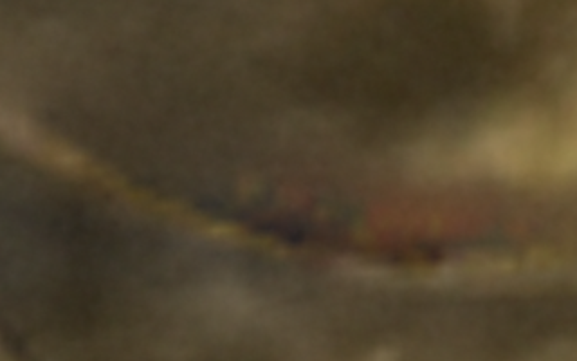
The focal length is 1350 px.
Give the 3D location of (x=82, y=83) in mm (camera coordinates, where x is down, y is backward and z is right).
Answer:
(-12, -167, -26)

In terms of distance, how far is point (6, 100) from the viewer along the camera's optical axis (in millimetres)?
167

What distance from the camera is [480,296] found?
186mm

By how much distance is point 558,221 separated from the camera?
184 mm

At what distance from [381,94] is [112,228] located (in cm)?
3.9

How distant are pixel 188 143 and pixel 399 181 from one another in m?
0.029

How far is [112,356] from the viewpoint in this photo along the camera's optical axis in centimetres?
18.0

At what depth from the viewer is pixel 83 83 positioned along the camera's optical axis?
16.8 centimetres

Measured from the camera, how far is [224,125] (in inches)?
6.78

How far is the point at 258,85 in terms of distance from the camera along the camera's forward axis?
0.562 ft

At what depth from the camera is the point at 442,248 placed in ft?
0.599

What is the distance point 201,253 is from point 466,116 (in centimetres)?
3.9

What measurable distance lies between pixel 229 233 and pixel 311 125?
0.059 feet

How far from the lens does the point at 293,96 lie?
0.172m

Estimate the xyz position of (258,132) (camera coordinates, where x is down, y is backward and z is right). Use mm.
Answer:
(-6, -173, -4)

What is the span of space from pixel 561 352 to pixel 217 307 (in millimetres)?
49

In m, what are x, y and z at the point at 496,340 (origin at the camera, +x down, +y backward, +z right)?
(0.022, -0.189, 0.029)
